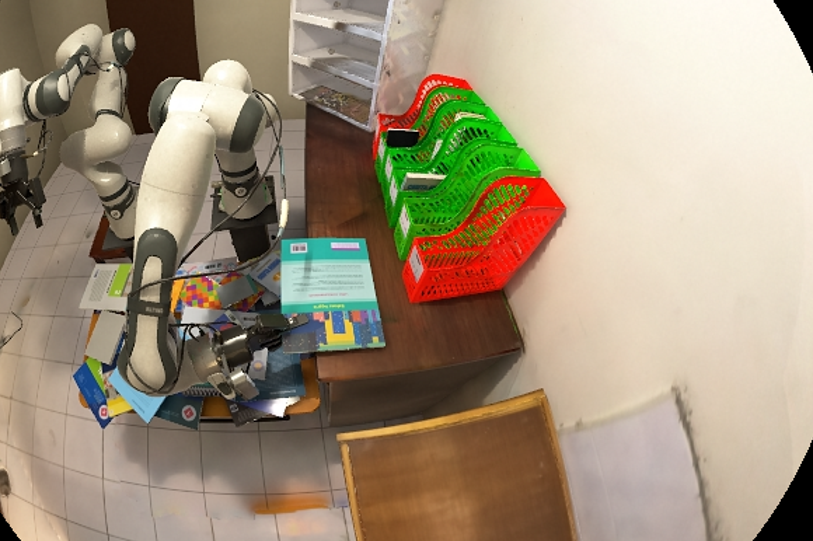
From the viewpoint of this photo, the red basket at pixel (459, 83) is 85.4cm away.
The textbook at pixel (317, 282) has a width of 19.3cm.
